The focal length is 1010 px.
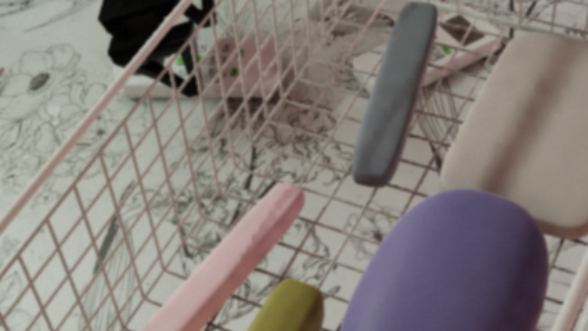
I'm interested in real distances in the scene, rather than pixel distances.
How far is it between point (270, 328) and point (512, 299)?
2.78 inches

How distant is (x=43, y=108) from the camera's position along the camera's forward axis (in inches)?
34.01

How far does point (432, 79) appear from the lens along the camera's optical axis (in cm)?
84.5

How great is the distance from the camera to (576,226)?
327 millimetres

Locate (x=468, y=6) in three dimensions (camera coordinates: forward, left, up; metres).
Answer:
(0.914, -0.156, 0.143)

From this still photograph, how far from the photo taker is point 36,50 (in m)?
0.916

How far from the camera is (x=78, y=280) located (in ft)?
2.422

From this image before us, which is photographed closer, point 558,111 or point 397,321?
point 397,321

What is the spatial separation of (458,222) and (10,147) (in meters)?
0.612

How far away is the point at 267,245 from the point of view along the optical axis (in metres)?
0.335

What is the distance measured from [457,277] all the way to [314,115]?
22.04 inches

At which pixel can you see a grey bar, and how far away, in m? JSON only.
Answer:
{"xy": [375, 164], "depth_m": 0.350}

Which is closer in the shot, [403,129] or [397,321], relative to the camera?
[397,321]

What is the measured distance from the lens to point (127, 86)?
0.850 metres

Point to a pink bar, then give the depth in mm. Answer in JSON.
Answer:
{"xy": [284, 204], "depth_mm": 341}

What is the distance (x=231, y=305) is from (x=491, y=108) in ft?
1.271

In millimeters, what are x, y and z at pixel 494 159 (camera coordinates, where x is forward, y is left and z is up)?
(347, -69, 2)

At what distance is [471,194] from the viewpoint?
307 mm

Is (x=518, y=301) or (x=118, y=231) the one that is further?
(x=118, y=231)
